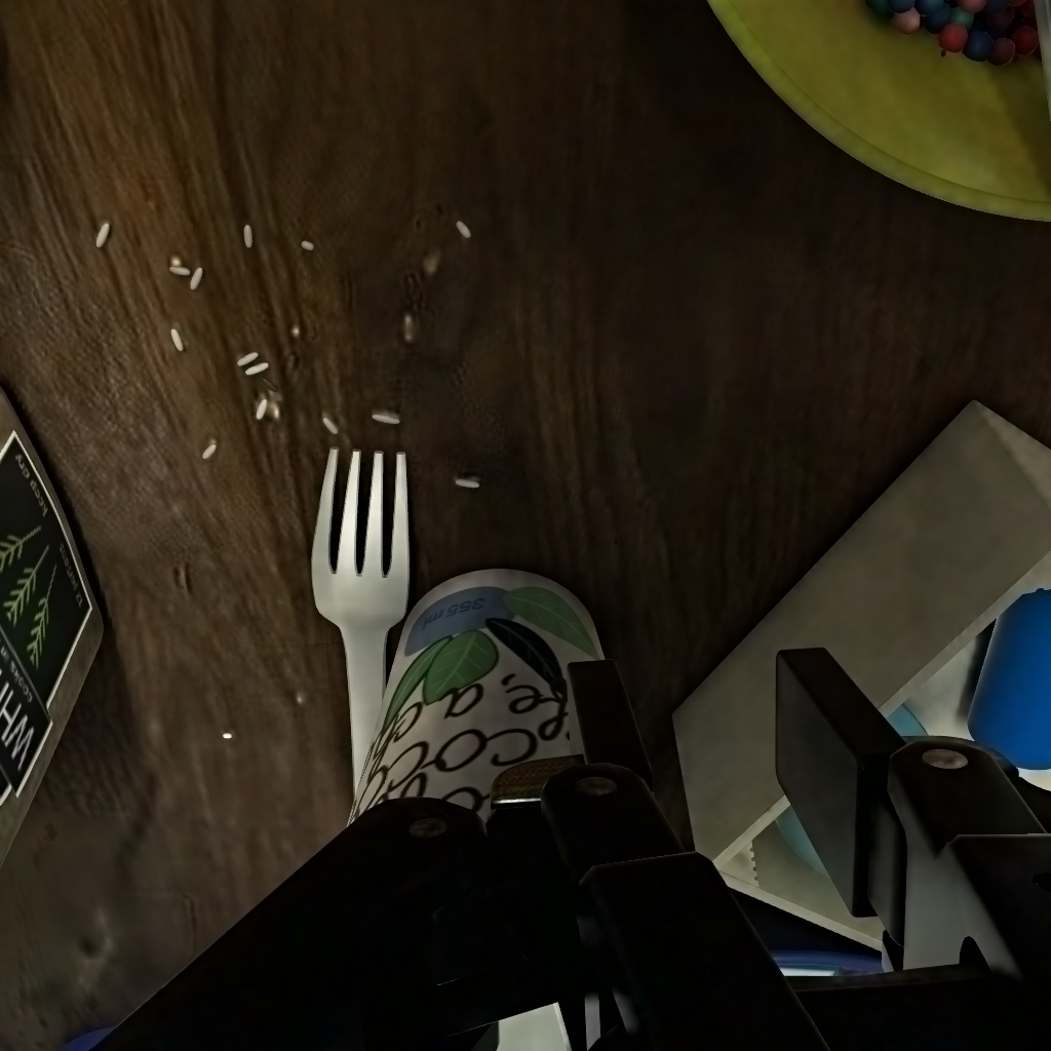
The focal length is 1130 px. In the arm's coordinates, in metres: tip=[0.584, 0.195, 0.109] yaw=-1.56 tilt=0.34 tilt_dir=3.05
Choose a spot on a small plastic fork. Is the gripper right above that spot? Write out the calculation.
Small plastic fork: pixel (353, 607)
Where the gripper would land: (615, 330)
Offset right in the image: about -0.073 m
Offset up in the image: about -0.073 m
Image right, in the arm's axes = (cos(yaw), sin(yaw)) = (cos(-1.56), sin(-1.56)) = (0.011, -1.000)
Image up, in the arm's axes = (-sin(yaw), cos(yaw)) = (1.000, 0.011)
Move = offset right * image right + offset up * image up = -0.073 * (0.011, -1.000) + (-0.073) * (1.000, 0.011) = (-0.074, 0.072) m
Goal = tip + move = (0.584, 0.195) + (-0.074, 0.072) = (0.510, 0.267) m
Length of the move = sqrt((-0.074)^2 + 0.072^2) = 0.103 m
Lined up (within 0.02 m)? 0.103 >= 0.02, so no
